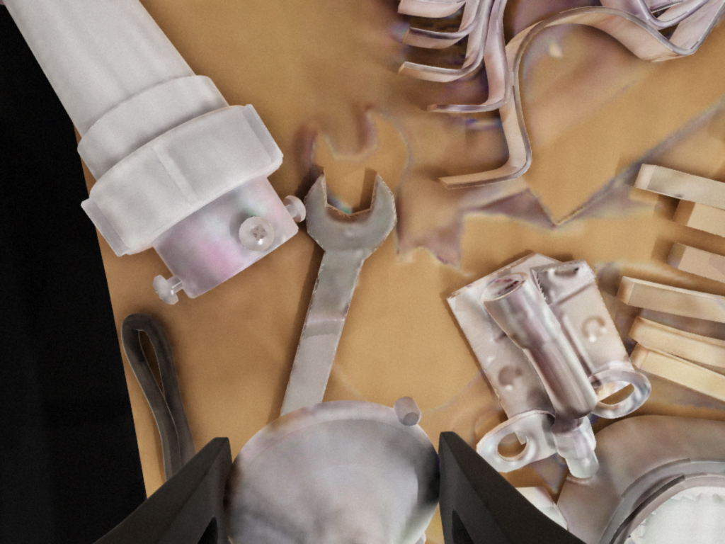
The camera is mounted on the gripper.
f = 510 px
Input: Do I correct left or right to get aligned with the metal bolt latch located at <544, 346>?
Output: right
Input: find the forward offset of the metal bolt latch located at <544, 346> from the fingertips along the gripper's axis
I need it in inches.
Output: Estimated 1.1 inches.
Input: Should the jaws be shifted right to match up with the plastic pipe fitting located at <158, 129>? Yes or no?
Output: no
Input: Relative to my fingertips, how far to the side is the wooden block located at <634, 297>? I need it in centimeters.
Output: My estimate is 8.1 centimeters right.
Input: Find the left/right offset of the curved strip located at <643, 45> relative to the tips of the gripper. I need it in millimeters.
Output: That's 73 millimeters right.
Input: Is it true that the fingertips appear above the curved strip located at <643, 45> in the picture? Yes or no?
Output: No.
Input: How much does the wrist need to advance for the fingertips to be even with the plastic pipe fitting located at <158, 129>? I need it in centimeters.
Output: 1.7 centimeters more.
